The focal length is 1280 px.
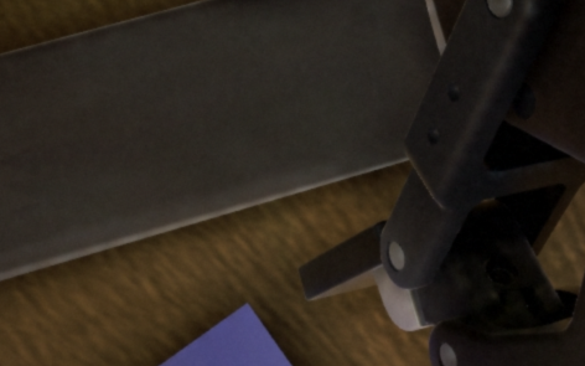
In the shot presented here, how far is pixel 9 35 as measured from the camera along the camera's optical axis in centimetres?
28.4

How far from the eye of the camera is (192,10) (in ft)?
0.874

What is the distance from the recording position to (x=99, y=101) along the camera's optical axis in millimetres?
259

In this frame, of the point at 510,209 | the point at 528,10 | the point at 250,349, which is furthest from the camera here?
the point at 250,349

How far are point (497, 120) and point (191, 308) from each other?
111 mm

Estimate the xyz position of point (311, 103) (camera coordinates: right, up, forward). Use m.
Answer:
(0.004, 0.016, 0.261)

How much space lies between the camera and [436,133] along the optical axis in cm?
18.5

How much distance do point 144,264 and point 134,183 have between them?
0.075 ft

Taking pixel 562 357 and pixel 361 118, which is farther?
pixel 361 118

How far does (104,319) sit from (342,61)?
7.3cm

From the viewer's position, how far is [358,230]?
0.271 m

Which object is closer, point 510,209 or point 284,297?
point 510,209

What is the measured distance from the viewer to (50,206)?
254 mm

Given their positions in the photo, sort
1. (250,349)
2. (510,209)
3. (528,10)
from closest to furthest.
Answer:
1. (528,10)
2. (510,209)
3. (250,349)

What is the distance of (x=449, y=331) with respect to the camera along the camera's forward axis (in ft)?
0.643

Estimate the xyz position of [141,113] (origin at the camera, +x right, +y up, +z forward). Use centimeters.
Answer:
(-3.0, 1.4, 25.9)

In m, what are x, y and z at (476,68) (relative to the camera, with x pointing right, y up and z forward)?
(0.025, 0.015, 0.171)

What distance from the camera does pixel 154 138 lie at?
10.14 inches

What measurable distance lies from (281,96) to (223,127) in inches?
0.53

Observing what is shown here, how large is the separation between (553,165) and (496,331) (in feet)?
0.088

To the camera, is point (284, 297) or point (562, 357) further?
point (284, 297)

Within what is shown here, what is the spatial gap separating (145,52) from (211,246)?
1.69 inches

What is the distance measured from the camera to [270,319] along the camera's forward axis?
0.269 meters
